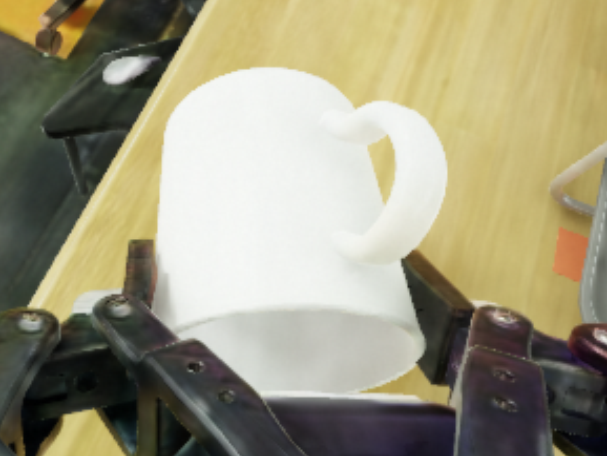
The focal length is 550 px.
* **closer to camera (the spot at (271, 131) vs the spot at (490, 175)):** the spot at (271, 131)
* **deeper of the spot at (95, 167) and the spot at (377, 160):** the spot at (95, 167)
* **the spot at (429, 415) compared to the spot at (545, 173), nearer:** the spot at (429, 415)
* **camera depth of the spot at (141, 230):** 22.4 centimeters
